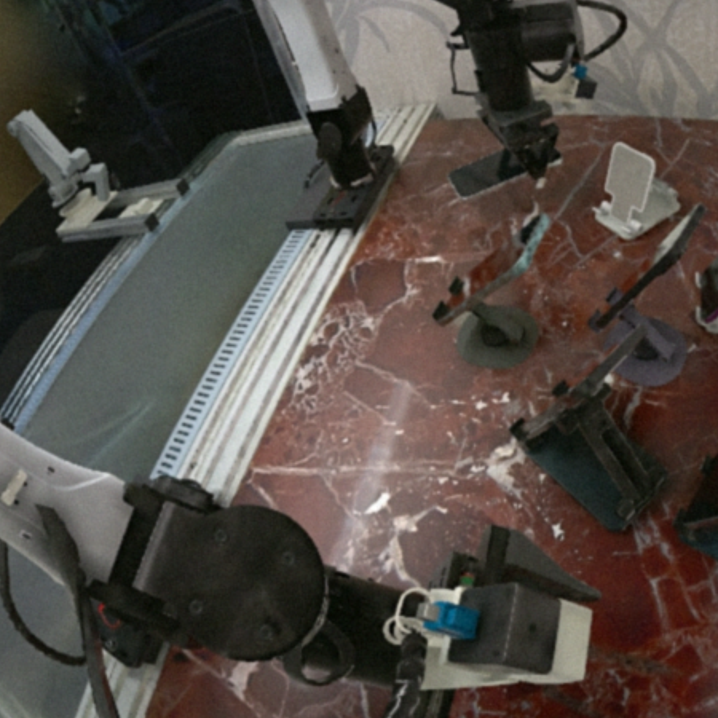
The black phone stand at (x=603, y=457) or the dark gray phone stand at (x=487, y=345), farther from camera? Answer in a sentence.
Of the black phone stand at (x=603, y=457) and the dark gray phone stand at (x=487, y=345), the more distant from the viewpoint is the dark gray phone stand.
What depth would a depth sensor at the camera report for the white phone stand at (x=626, y=181), in centimetres? No need to be exact. Answer in a sentence.
In this image, the depth of the white phone stand at (x=626, y=181) is roughly 48 cm.
Farther one, pixel (x=80, y=490) or pixel (x=603, y=535)? Answer in a sentence.
Of pixel (x=80, y=490) and pixel (x=603, y=535), the more distant from the viewpoint is pixel (x=603, y=535).
Report the depth value at pixel (x=131, y=262). I need it in centimetres. No need to be exact. Tell me briefly.
Pixel (x=131, y=262) sits 89 cm from the camera.
Need depth of pixel (x=632, y=414) from the camera. I need it in centimetres. No need to be exact. Tell me briefly.
From the lens, pixel (x=632, y=414) is about 39 cm away.
how far is it the white phone stand at (x=626, y=181) to the black phone stand at (x=603, y=457)
I need it in centimetres. No need to be exact. Answer in a sentence.
The estimated distance from the black phone stand at (x=603, y=457) to the white phone stand at (x=626, y=181) is 35 cm.
Tell me the distance from the camera to pixel (x=358, y=197). I need it in centimetres. No need to be exact. Tell me briefly.
Looking through the camera, pixel (x=358, y=197) is about 69 cm away.
Range to pixel (x=118, y=678), in centimetres? No need to be exact. Tell me briefly.
Along the camera's viewing axis, pixel (x=118, y=678) is 39 cm out.
